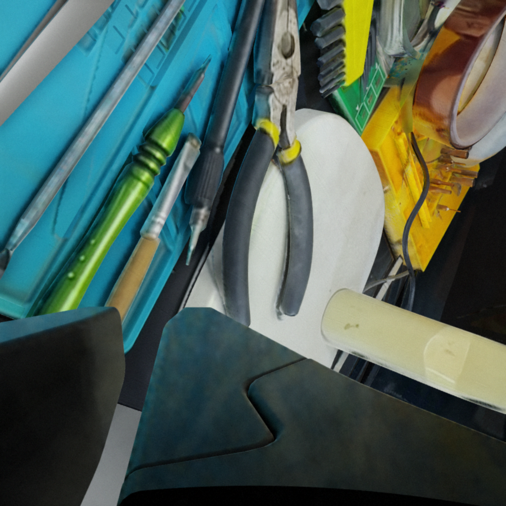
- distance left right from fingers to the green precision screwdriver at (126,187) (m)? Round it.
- Roughly 0.03m left.
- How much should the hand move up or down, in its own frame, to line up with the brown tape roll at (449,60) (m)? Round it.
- Move the gripper 0.03m up.
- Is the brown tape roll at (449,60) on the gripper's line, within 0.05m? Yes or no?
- No.
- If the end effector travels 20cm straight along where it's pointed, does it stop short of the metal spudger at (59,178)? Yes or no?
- No.
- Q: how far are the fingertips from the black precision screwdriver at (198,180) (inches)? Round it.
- It's 5in.
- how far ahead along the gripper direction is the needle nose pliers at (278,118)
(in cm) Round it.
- It's 16cm.
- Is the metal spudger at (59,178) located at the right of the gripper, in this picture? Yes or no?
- No.
